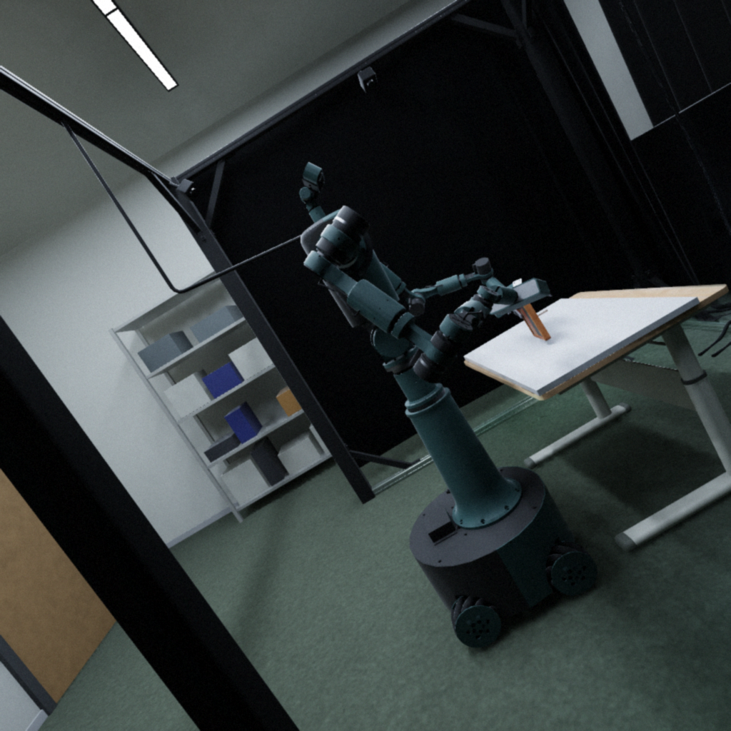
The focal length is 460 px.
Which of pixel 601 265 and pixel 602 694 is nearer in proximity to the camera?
pixel 602 694

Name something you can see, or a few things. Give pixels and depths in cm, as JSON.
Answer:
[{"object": "white board", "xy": [527, 366], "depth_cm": 147.8}]

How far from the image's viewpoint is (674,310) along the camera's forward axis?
124.7 cm

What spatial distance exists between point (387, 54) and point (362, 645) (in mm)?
2726

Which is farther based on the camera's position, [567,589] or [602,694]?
[567,589]

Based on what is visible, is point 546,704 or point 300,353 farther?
point 300,353

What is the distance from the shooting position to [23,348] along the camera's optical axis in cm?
70.1

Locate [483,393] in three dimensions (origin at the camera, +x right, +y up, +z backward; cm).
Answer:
(74.6, -17.8, -289.2)

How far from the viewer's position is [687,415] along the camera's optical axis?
1.810 meters

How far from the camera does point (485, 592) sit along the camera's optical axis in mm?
1325

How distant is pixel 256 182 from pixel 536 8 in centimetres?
171.1

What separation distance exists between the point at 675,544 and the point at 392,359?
97.1cm

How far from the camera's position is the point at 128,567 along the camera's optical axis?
684 mm

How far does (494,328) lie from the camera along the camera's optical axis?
2791mm

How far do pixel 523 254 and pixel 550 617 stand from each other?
196.5 cm

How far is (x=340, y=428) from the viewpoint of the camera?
2.862 meters

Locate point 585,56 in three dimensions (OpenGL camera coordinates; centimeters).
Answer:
(107.4, 151.5, -224.1)

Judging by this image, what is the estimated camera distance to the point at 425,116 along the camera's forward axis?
99.46 inches
